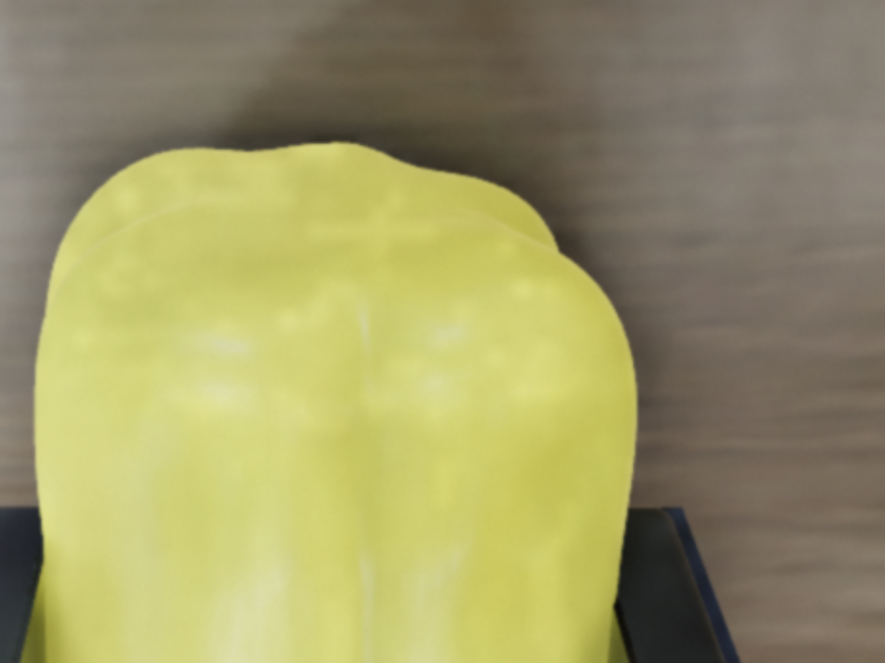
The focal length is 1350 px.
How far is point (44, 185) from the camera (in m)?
0.105
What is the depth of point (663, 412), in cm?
11.7
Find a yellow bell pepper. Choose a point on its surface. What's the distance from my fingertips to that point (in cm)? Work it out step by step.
Where the fingertips would meet: pixel (322, 598), depth ≈ 10.7 cm
Yellow bell pepper: pixel (351, 362), depth ≈ 7.7 cm
Ahead = object depth - fingertip depth = 7.7 - 10.7 = -3.0 cm
Right of the fingertips ≈ 0.1 cm
Down from the fingertips ≈ -1.5 cm
Distance = sqrt(ahead^2 + right^2 + down^2) = sqrt((-3.0)^2 + 0.1^2 + (-1.5)^2) = 3.4 cm
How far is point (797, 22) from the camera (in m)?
0.097
